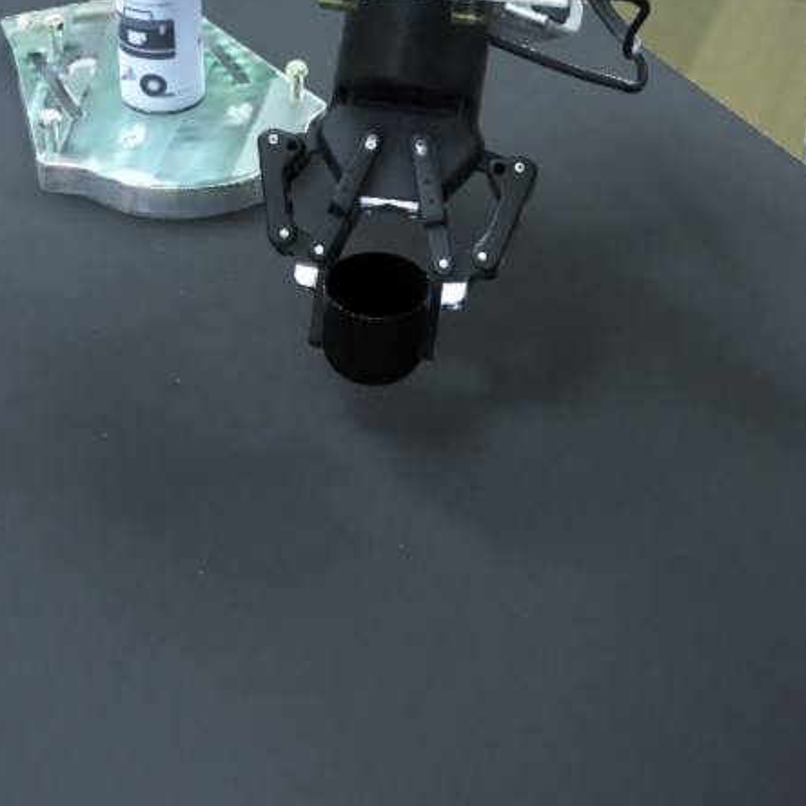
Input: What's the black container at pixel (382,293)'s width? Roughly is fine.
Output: 0.05 m
